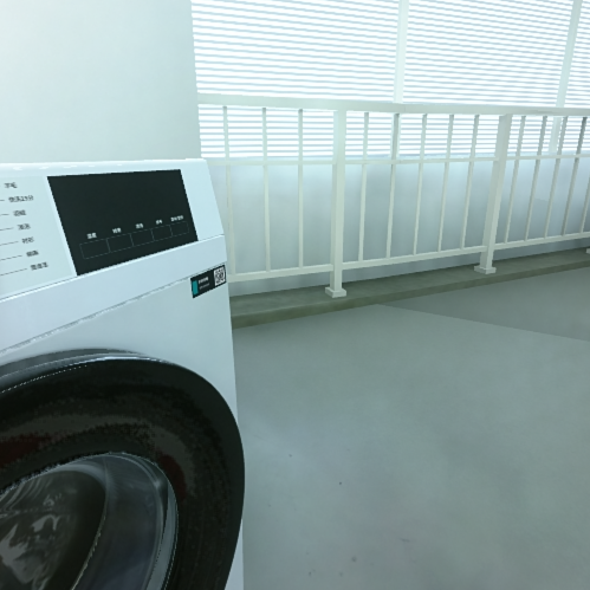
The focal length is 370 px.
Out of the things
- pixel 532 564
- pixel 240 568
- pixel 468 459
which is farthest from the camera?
pixel 468 459

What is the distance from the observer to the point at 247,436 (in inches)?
47.69

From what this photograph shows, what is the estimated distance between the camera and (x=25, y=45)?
0.701 meters

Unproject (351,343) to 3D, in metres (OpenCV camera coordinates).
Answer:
(0.257, 0.218, 1.794)

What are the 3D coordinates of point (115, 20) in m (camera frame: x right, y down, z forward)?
(-0.466, -0.710, 0.866)

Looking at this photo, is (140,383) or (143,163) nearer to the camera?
(140,383)

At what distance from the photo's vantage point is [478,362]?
165.3 centimetres

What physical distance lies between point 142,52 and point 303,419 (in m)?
1.229

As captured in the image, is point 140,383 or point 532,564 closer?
point 140,383

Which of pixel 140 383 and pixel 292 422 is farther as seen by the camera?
pixel 292 422

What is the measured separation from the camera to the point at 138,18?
92.4 cm

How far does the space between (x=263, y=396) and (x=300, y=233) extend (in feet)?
3.101

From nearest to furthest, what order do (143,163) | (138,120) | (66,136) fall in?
(143,163), (66,136), (138,120)

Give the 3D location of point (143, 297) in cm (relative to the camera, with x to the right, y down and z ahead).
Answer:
(-15.3, 0.1, 36.4)

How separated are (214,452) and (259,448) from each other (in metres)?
0.782

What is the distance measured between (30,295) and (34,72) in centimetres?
76.5

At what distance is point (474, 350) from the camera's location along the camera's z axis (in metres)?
1.746

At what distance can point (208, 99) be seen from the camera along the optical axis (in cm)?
158.0

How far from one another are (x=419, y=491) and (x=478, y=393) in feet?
1.813

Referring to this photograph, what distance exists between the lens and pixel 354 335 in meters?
1.874

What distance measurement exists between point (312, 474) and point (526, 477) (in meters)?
0.575

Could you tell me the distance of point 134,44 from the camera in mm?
927

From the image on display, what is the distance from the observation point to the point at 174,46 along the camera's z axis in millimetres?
1049
